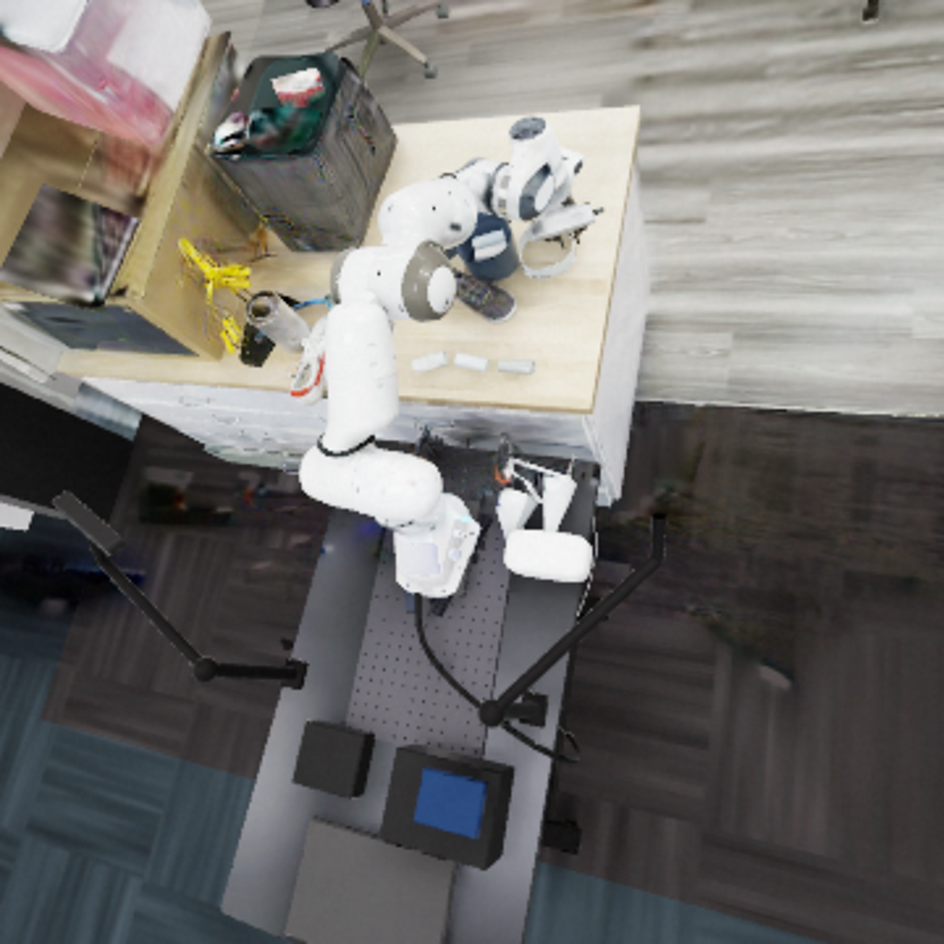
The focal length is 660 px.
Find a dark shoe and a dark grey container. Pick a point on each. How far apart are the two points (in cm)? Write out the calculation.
Dark shoe: pixel (494, 300), depth ≈ 153.5 cm
Dark grey container: pixel (323, 158), depth ≈ 150.3 cm
Gap in the image plane ≈ 49.8 cm
Depth gap = 153.5 - 150.3 = 3.2 cm
Distance = √(gap in the image plane² + depth gap²) = √(49.8² + 3.2²) = 49.9 cm
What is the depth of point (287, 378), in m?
1.697
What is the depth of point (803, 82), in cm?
251.0
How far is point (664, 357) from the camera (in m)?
2.335
